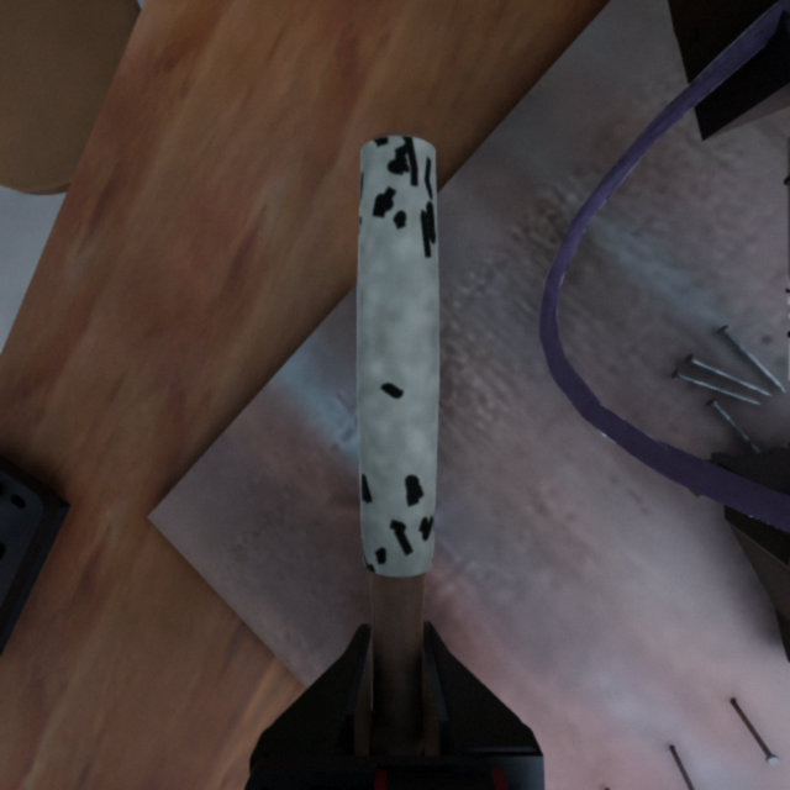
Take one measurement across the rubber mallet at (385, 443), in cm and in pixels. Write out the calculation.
Real span: about 2.8 cm
Opposite edges: (357, 443), (436, 443)
Apparent span = 436 - 357 = 79 px
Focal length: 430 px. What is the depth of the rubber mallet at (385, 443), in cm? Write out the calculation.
Distance = focal length * real span / apparent span = 430 * 2.8 / 79 = 15.2 cm
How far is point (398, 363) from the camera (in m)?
0.140
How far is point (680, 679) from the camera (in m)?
0.199
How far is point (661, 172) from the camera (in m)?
0.189
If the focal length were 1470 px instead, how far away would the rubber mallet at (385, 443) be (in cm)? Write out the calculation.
Distance = focal length * real span / apparent span = 1470 * 2.8 / 79 = 52.1 cm
